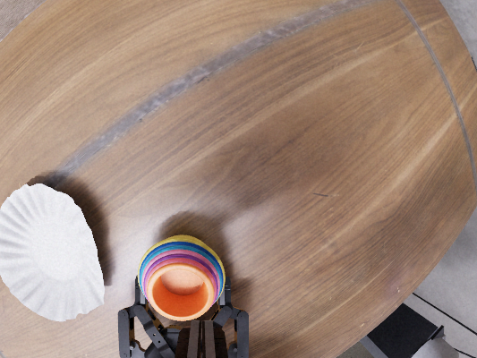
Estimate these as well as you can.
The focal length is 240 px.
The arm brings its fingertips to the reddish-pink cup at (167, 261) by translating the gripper 3.0 centimetres left, 2.5 centimetres up and 6.7 centimetres forward.
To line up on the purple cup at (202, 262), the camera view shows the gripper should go up.
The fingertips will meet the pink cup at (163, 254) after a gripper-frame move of 3.5 centimetres left, 2.8 centimetres up and 7.6 centimetres forward.
